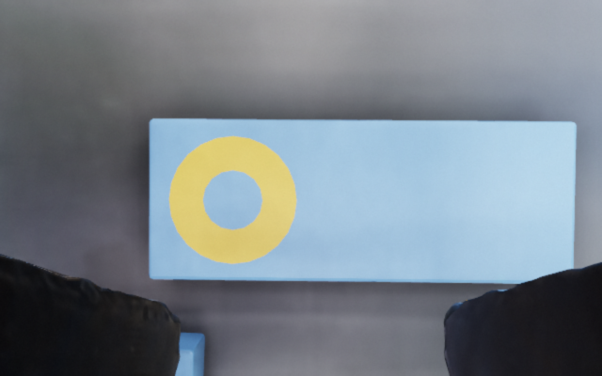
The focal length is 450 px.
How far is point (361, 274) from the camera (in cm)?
11.5
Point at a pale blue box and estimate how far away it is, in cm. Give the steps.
Location: (489, 204)
Opposite edges: (149, 198), (574, 202)
Apparent size = √((574 − 149)² + (202 − 198)²) = 425 px
Actual size ≈ 10.9 cm
Distance from the camera = focal length × actual size ÷ apparent size = 450 × 10.9 ÷ 425 = 11.5 cm
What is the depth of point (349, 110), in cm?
13.2
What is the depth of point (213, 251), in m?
0.115
